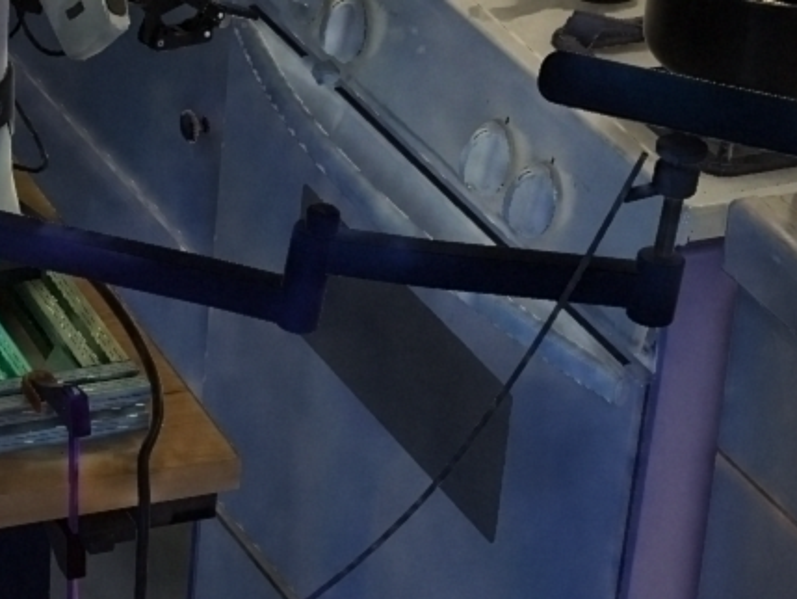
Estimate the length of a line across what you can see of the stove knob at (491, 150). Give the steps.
Physical span ~ 5.4 cm
Edge pixels: (473, 187), (503, 127)
Span in the image = sqrt((503 - 473)**2 + (187 - 127)**2) = 67 px
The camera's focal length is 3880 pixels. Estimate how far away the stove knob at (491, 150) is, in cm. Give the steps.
Distance from the camera = focal length * physical span / span in the image = 3880 * 5.4 / 67 = 312.7 cm
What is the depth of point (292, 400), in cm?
349.3
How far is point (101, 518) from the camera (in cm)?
276.2
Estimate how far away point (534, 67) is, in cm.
303.0
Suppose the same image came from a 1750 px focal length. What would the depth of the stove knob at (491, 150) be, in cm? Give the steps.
Distance from the camera = focal length * physical span / span in the image = 1750 * 5.4 / 67 = 141.0 cm
